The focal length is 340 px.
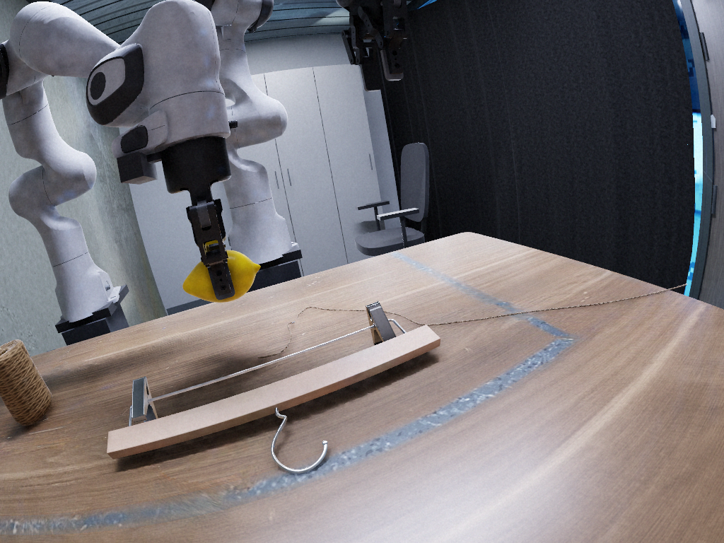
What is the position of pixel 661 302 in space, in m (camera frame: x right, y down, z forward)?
(0.397, 0.042, 0.325)

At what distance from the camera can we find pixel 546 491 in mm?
167

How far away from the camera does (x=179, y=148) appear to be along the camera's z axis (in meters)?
0.29

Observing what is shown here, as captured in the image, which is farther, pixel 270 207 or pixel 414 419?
pixel 270 207

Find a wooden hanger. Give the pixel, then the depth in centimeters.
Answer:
(274,399), 28.3 centimeters

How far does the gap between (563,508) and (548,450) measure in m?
0.05

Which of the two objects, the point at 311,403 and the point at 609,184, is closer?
the point at 311,403

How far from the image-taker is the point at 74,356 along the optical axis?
0.46m

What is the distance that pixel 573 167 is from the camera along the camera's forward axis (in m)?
1.50

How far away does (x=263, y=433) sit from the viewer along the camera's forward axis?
10.67 inches

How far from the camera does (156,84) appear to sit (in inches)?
10.42

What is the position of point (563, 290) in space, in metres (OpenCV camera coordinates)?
(0.287, 0.027, 0.423)

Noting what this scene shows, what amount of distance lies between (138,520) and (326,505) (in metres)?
0.15

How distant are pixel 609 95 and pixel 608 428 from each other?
163.3 cm

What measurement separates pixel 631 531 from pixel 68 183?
1.00m

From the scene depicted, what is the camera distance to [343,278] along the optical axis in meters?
0.62

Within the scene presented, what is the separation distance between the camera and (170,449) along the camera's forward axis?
0.25 meters

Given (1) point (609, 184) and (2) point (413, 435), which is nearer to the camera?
(2) point (413, 435)
